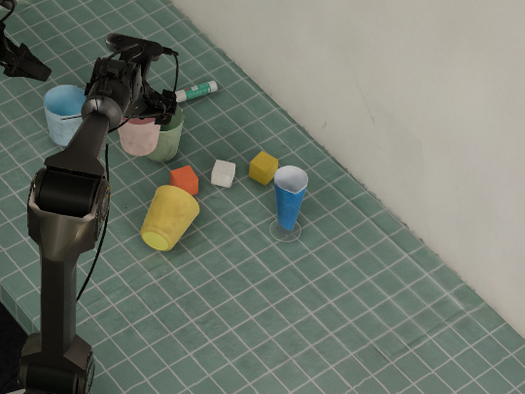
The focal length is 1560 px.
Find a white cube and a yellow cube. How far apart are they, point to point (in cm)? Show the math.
White cube: pixel (225, 173), depth ≈ 254.8 cm
Yellow cube: pixel (262, 164), depth ≈ 255.8 cm
Gap across the image ≈ 6.4 cm
Depth gap = 255.8 − 254.8 = 1.0 cm
Distance = √(gap across the image² + depth gap²) = √(6.4² + 1.0²) = 6.5 cm
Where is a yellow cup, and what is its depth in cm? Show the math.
Pixel: (161, 223)
Opposite edges: (153, 248), (183, 189)
Apparent span = √((183 − 153)² + (248 − 189)²) = 66 px
Actual span ≈ 10.4 cm
Depth = focal length × actual span / apparent span = 1560 × 10.4 / 66 = 245.8 cm
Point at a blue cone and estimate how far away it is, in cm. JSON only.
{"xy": [290, 187], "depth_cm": 246.1}
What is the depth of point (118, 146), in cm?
262.0
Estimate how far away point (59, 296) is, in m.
2.032
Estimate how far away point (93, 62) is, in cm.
276.7
